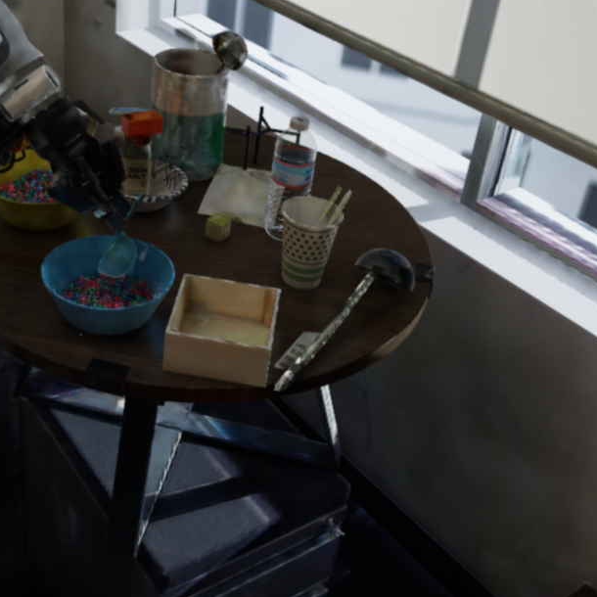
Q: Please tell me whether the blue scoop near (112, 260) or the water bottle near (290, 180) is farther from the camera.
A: the water bottle
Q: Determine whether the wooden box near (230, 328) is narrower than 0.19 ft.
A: no
